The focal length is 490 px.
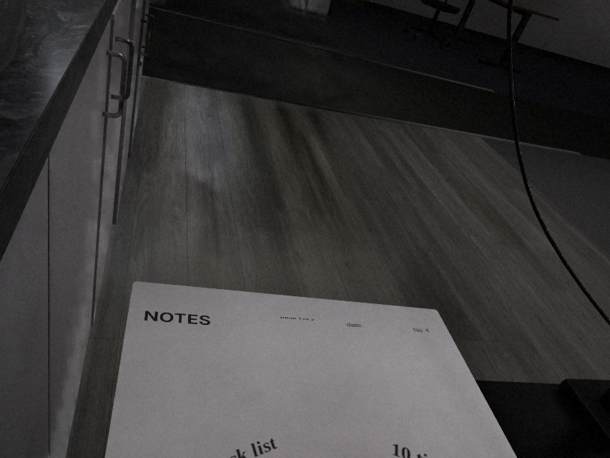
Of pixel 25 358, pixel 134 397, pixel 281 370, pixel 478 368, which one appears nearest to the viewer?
pixel 134 397

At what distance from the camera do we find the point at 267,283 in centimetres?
160.6

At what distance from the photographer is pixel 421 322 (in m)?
0.450

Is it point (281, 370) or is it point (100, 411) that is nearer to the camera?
point (281, 370)

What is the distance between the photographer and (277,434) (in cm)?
31.4

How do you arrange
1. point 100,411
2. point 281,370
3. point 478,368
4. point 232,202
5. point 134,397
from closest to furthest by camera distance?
point 134,397
point 281,370
point 100,411
point 478,368
point 232,202

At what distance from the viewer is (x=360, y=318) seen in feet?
1.409

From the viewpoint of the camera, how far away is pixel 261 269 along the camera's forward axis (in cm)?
165.3

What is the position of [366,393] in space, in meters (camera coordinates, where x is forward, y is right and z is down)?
(0.363, 0.045, 0.122)

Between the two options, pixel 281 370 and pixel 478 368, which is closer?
pixel 281 370

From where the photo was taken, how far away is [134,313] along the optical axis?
361mm

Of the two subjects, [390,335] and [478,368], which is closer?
[390,335]

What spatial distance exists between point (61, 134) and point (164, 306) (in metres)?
0.194

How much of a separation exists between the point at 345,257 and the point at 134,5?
44.02 inches

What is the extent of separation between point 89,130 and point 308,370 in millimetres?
461

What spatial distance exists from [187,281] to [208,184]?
2.016ft

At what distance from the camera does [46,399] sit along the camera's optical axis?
54.5cm

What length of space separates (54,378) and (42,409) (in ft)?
0.216

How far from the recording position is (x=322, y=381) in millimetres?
361

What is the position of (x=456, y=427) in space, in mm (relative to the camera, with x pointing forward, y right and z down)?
(362, 111, 146)

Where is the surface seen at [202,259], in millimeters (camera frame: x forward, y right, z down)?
(1606, -340, 101)

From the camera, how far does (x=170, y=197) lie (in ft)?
6.048

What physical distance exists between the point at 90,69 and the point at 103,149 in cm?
31.6
